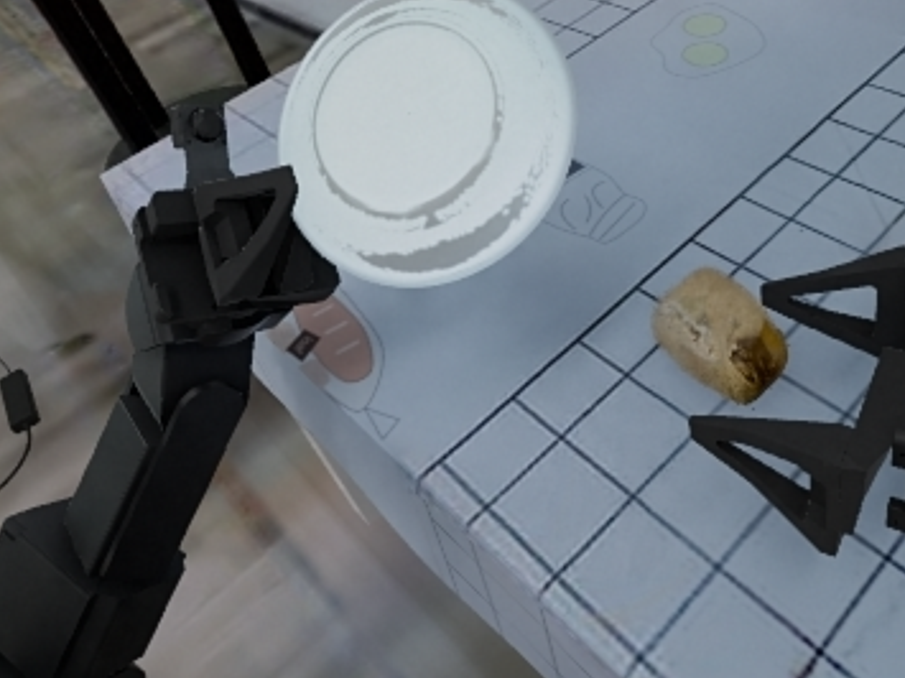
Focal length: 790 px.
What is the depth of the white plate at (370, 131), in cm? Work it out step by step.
Physical size ~ 15.4 cm
Edge pixels: (313, 245), (540, 19)
Size in pixels = sqrt((540 - 313)**2 + (245 - 19)**2) = 320 px
Distance = focal length * physical size / size in pixels = 790 * 15.4 / 320 = 38.0 cm
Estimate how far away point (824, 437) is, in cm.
31.5
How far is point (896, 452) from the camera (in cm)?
31.4
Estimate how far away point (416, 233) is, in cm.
35.9
